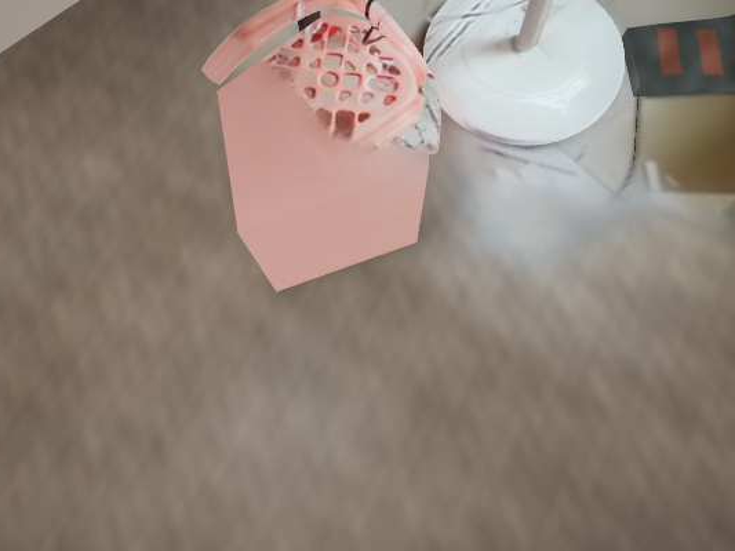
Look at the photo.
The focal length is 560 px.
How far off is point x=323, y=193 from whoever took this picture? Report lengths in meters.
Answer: 0.688
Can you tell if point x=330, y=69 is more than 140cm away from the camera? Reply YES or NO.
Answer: NO
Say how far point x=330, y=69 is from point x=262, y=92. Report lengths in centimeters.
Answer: 9.5
